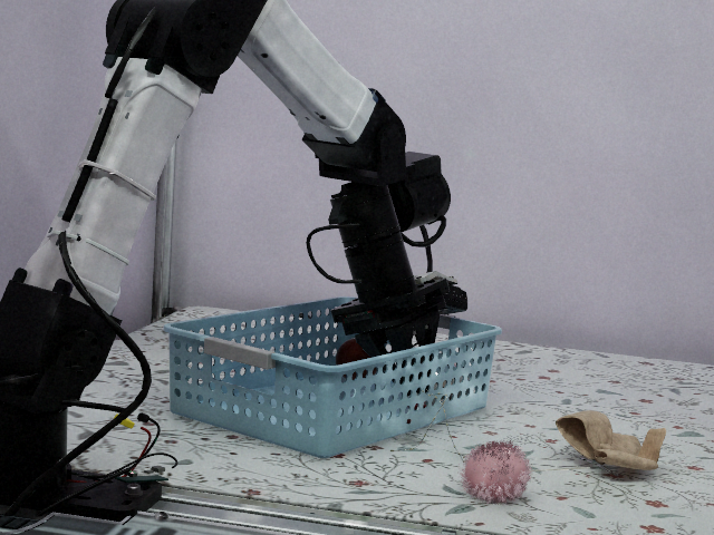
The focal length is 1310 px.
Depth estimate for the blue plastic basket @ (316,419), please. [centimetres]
It's about 113 cm away.

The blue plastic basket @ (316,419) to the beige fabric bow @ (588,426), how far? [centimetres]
It's about 24 cm.

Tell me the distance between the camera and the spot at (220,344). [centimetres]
It's 117 cm away.

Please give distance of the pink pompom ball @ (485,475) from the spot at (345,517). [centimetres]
It comes to 12 cm.

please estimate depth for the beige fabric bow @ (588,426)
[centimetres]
116 cm.

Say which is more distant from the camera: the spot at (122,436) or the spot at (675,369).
The spot at (675,369) is further away.

